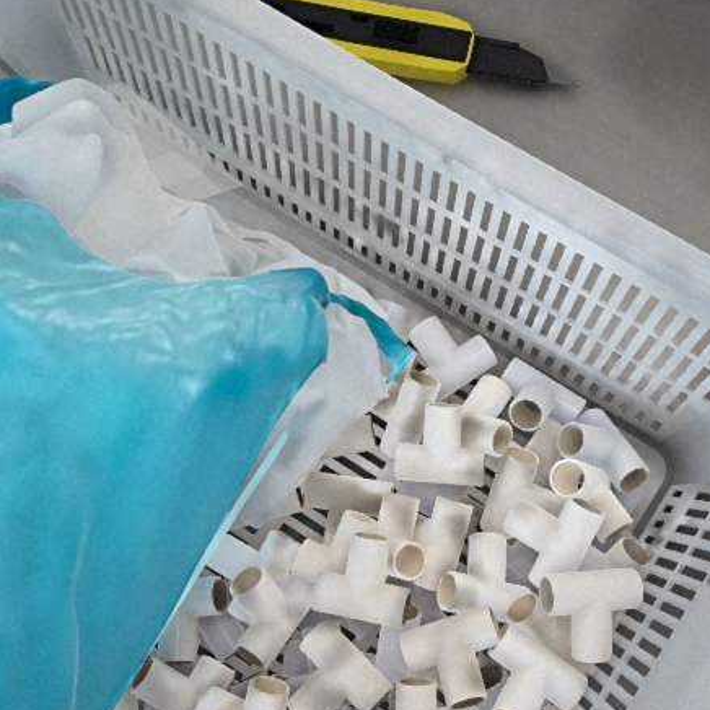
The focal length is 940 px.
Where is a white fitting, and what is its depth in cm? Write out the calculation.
Pixel: (450, 460)
Opposite edges: (438, 483), (444, 402)
Span in the image = √((444 − 438)² + (483 − 402)²) = 81 px
Actual span ≈ 4.1 cm
Distance from the camera = focal length × actual span ÷ span in the image = 940 × 4.1 ÷ 81 = 47.6 cm
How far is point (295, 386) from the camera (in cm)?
34.8
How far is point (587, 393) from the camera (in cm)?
48.4
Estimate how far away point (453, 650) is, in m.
0.42
